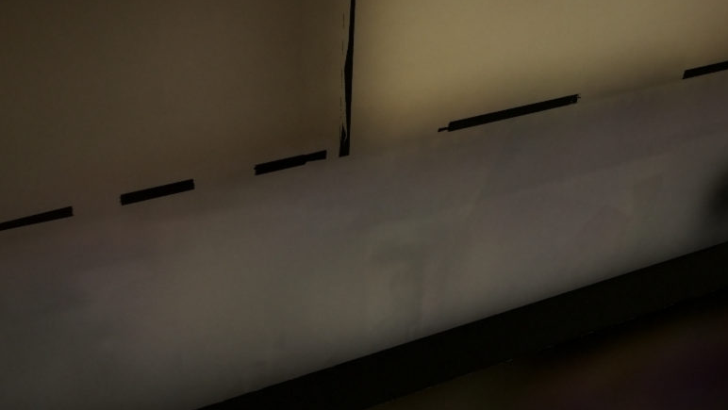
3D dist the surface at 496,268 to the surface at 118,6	2.3 ft
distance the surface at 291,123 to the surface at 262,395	1.3 ft
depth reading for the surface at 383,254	4.4 ft
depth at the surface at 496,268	4.8 ft
